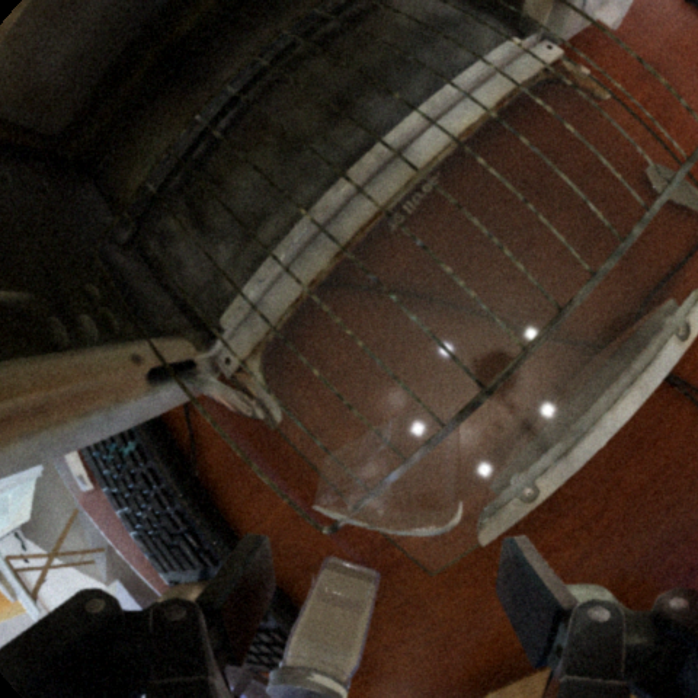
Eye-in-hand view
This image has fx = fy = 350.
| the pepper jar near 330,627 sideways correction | left by 3 cm |
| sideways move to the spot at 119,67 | left by 19 cm |
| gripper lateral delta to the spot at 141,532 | left by 22 cm |
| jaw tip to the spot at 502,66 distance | 24 cm |
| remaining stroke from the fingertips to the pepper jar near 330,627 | 5 cm |
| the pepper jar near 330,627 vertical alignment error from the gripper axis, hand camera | down by 9 cm |
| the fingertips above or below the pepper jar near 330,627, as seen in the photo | above |
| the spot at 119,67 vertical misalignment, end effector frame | up by 26 cm |
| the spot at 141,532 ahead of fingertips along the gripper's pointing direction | 13 cm |
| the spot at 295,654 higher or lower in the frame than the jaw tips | lower |
